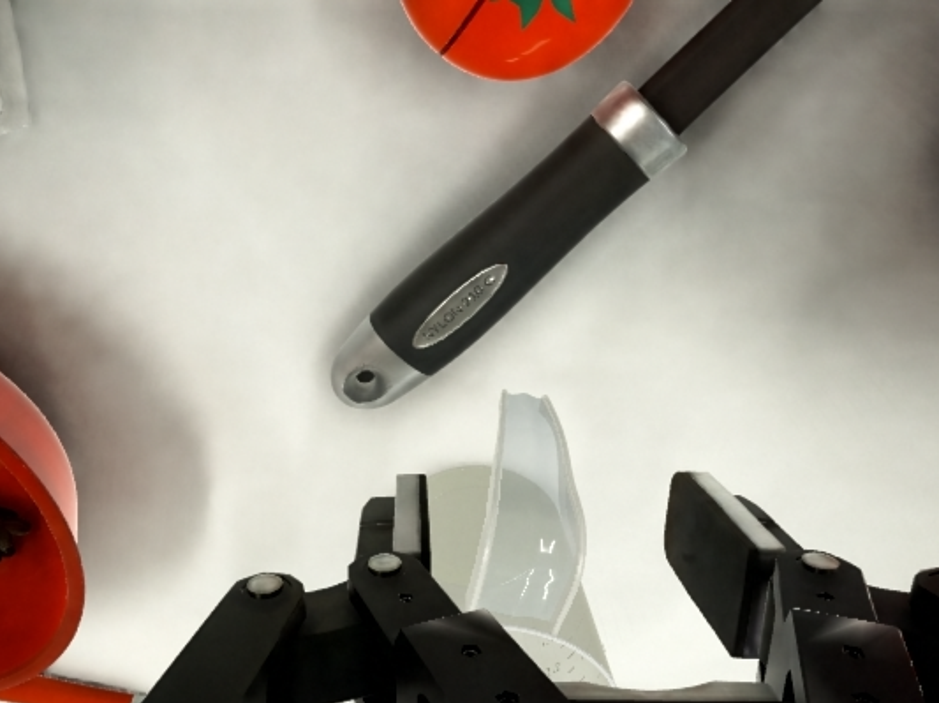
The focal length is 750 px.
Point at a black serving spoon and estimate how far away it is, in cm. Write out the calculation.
Position in the image: (612, 147)
Edges: (543, 158), (600, 222)
Size in pixels = √((600 − 543)² + (222 − 158)²) = 86 px
Physical size ≈ 2.3 cm
Distance = focal length × physical size ÷ size in pixels = 750 × 2.3 ÷ 86 = 20.1 cm
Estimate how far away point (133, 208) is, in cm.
23.6
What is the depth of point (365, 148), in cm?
22.1
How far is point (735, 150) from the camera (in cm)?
21.4
